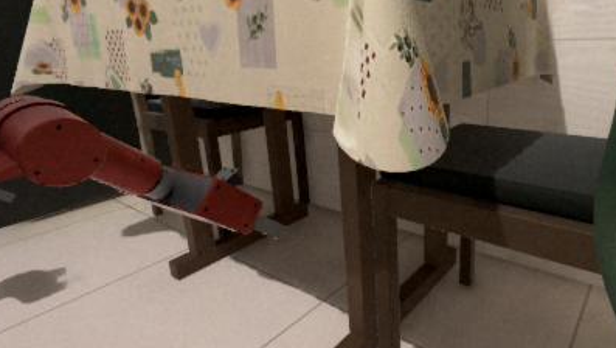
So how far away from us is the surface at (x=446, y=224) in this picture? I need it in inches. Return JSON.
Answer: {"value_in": 22}
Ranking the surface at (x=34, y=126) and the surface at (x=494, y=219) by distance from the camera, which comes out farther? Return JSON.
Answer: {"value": "surface at (x=494, y=219)"}
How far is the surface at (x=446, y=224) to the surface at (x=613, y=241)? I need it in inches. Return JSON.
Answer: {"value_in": 10}
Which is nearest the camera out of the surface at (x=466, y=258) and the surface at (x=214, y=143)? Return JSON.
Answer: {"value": "surface at (x=466, y=258)"}
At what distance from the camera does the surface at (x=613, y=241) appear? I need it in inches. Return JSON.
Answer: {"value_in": 12}
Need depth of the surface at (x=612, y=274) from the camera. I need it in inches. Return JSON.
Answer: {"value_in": 12}
